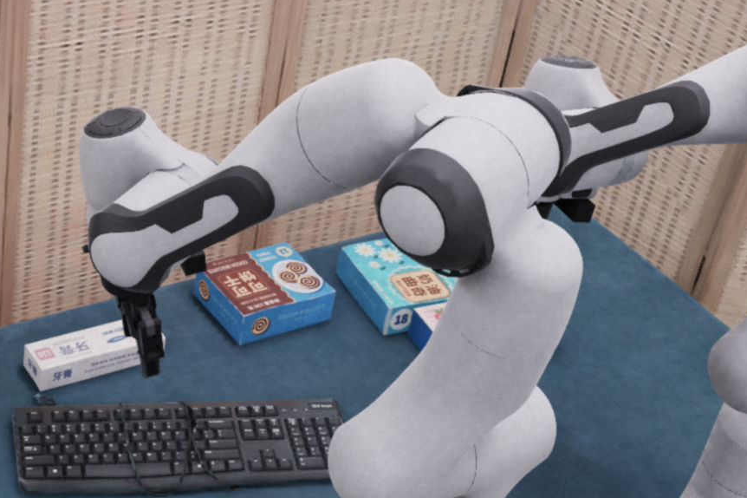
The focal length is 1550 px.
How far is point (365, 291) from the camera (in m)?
2.340
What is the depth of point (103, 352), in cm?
213.7
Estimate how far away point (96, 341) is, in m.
2.154
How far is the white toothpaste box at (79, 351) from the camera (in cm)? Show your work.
Actual span ≈ 6.9 cm
Edge pixels: (74, 332), (86, 378)
Apparent span = √((86 − 74)² + (378 − 332)²) = 48 px
Distance from the camera = focal length × actual span ÷ apparent span = 1550 × 6.9 ÷ 48 = 222.8 cm
